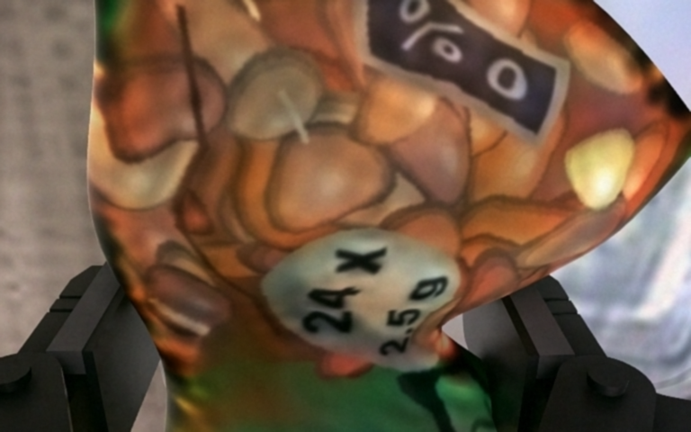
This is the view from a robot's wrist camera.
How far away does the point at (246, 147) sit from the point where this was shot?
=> About 8.8 centimetres.
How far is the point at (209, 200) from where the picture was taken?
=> About 8.9 centimetres.
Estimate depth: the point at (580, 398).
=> 8.4 centimetres from the camera.
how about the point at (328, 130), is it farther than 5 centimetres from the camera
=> yes
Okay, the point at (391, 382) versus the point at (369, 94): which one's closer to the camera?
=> The point at (369, 94).
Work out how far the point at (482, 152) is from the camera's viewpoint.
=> Its depth is about 8.9 centimetres.
